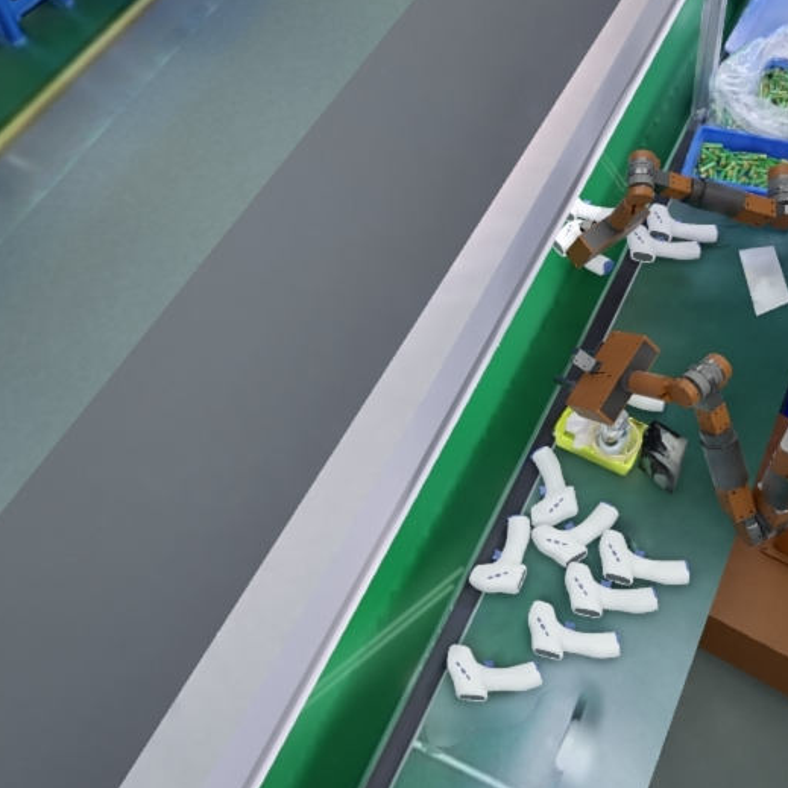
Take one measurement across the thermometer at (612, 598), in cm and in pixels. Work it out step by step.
Physical span ≈ 14.6 cm
Edge pixels: (564, 583), (650, 611)
Span in the image = sqrt((650 - 564)^2 + (611 - 583)^2) = 90 px
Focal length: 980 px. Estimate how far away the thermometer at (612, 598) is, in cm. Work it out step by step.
Depth = focal length * physical span / span in the image = 980 * 14.6 / 90 = 159.0 cm
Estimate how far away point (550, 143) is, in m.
1.756
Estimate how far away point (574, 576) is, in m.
1.697
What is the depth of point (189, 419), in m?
1.069
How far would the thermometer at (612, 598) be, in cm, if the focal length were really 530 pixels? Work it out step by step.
Depth = focal length * physical span / span in the image = 530 * 14.6 / 90 = 86.0 cm
